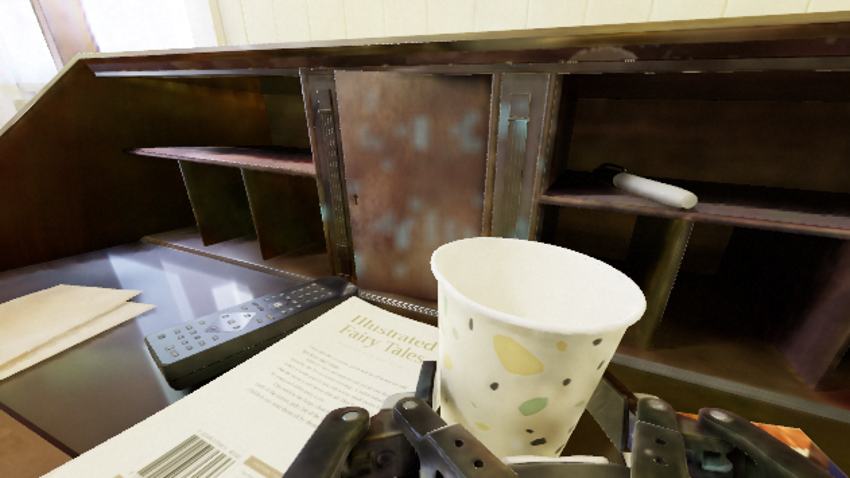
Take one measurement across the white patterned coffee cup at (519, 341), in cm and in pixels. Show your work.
Actual span ~ 6.9 cm
Edge pixels: (438, 293), (596, 387)
Span in pixels = sqrt((596 - 438)**2 + (387 - 293)**2) = 184 px
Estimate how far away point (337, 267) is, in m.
0.397
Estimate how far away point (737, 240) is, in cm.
41.6
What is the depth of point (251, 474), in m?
0.154
